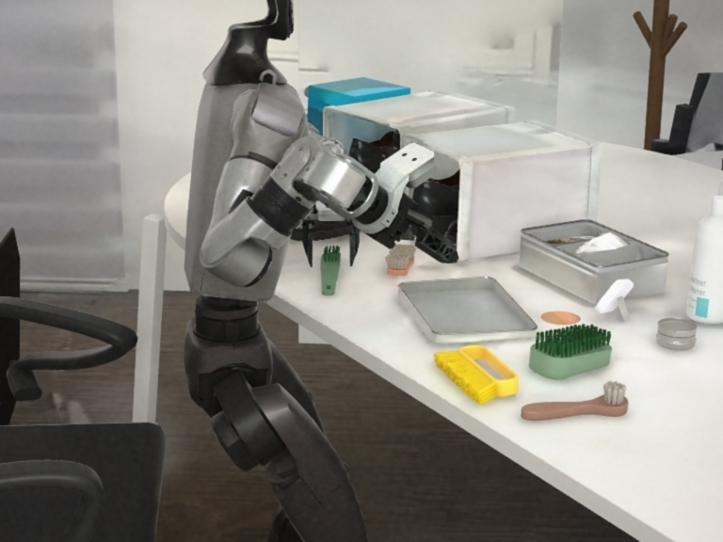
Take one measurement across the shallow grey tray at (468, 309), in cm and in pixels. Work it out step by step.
Actual size: about 16.7 cm
Edge pixels: (409, 314), (519, 306)
Apparent size = sqrt((519 - 409)^2 + (314 - 306)^2) = 110 px
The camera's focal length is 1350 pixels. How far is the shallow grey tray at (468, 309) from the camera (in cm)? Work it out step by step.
Depth = focal length * actual size / apparent size = 1350 * 16.7 / 110 = 205.0 cm
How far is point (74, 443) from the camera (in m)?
2.311
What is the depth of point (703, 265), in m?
1.990
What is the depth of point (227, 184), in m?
1.599
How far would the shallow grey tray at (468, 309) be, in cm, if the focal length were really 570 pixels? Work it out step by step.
Depth = focal length * actual size / apparent size = 570 * 16.7 / 110 = 86.5 cm
